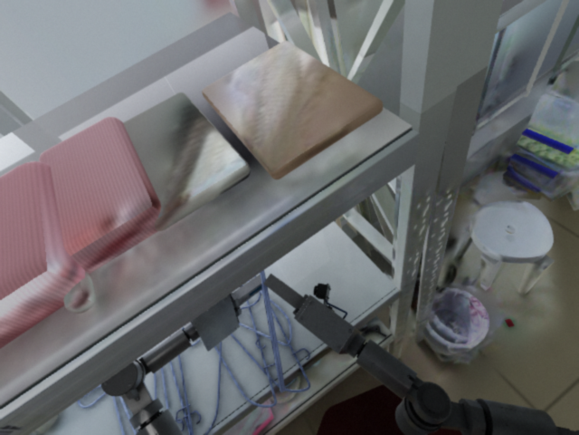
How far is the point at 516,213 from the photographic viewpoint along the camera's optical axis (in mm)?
1249

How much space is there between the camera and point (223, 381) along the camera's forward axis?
2.363 feet

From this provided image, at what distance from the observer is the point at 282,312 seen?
29.85 inches

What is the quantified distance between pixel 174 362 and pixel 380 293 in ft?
1.69

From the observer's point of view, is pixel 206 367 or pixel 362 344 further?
pixel 206 367

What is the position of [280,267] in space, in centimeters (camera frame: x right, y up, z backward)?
(-2.5, -13.1, -84.3)

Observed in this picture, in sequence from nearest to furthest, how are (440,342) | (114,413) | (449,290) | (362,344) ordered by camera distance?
(362,344)
(114,413)
(440,342)
(449,290)

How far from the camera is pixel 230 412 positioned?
2.236ft

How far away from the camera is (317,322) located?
1.572 ft

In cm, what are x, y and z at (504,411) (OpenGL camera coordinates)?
(31.1, -28.1, -46.7)

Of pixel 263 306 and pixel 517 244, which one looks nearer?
pixel 263 306

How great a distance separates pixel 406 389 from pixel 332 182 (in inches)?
12.96

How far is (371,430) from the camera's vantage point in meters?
1.12

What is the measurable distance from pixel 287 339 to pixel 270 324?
0.19m

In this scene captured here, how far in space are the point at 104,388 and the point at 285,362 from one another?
1.158 feet

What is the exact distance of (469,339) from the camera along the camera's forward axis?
1.36m

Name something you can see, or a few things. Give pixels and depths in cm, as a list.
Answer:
- white plastic stool (516,241): 119.0 cm
- waste bin (447,317): 145.0 cm

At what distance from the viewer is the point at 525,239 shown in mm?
1186
